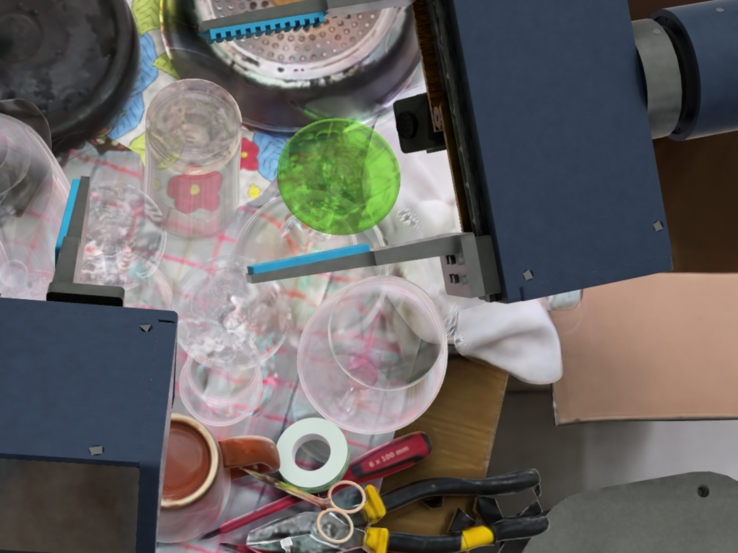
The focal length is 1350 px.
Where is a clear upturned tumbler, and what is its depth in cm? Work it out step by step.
Location: (191, 128)
Edges: (145, 157), (240, 159)
Size in the image = √((240 − 145)² + (159 − 157)²) = 95 px
Actual size ≈ 6.3 cm
Distance from the camera = focal length × actual size / size in the image = 1350 × 6.3 / 95 = 89.5 cm
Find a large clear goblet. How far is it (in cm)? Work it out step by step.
Location: (372, 374)
Edges: (333, 424), (415, 284)
Size in the image = √((415 − 333)² + (424 − 284)²) = 162 px
Actual size ≈ 9.6 cm
Distance from the camera = focal length × actual size / size in the image = 1350 × 9.6 / 162 = 80.0 cm
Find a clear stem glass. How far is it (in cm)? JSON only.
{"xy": [227, 382], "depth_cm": 85.1}
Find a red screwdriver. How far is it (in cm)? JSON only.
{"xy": [402, 456], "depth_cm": 93.2}
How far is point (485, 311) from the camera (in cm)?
93.4
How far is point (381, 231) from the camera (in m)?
0.999
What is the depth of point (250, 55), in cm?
97.9
